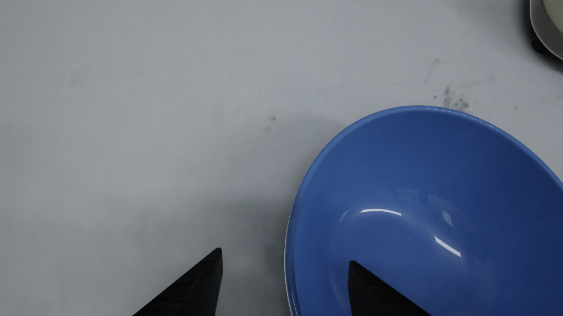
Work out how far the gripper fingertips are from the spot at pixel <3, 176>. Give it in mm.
146 millimeters.

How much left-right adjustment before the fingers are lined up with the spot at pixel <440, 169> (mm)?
Right 81 millimeters.

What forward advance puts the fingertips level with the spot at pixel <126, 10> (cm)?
12.5 centimeters.

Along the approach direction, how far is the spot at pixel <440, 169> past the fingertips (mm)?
66 millimeters.

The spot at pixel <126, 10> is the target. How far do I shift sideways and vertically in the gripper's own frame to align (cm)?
Left 9.7 centimeters; up 9.8 centimeters.

